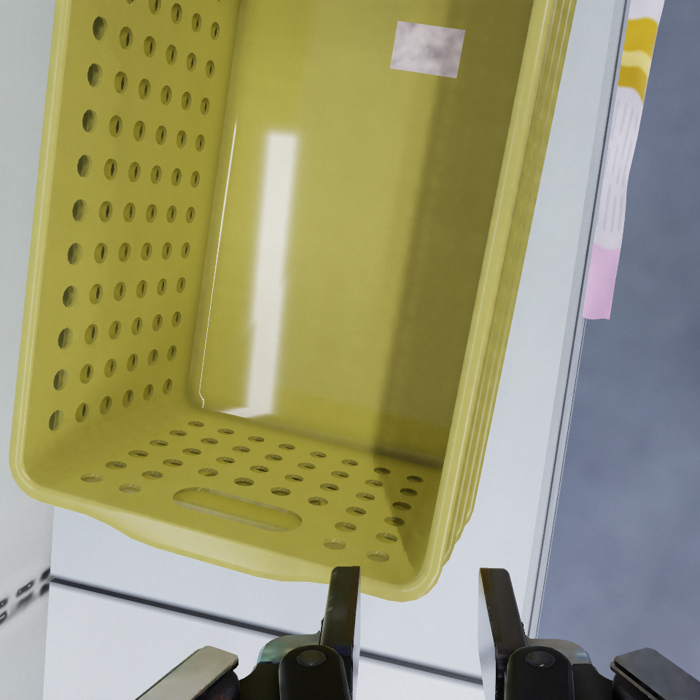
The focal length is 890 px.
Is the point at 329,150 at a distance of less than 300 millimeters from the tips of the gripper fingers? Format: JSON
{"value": true}

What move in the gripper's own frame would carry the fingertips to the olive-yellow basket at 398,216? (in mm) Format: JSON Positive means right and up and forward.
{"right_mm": -4, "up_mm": 73, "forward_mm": 207}

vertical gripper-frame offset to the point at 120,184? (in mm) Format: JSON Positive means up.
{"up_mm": 90}

